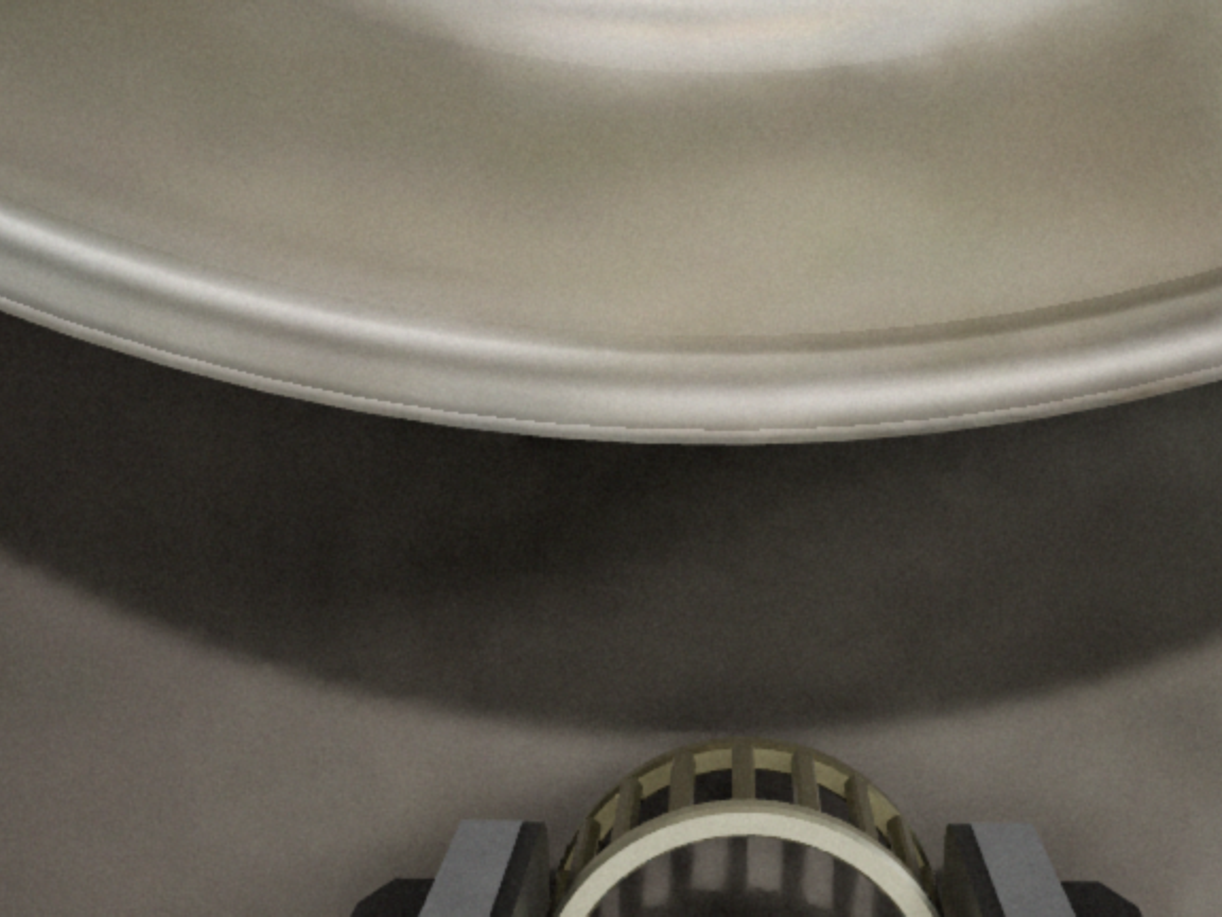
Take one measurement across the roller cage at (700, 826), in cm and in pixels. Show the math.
True span ≈ 2.8 cm
Edges: (577, 826), (911, 826)
Span in pixels = 911 − 577 = 334 px
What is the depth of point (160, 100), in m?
0.13
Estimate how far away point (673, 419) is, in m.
0.11
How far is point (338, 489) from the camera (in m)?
0.16
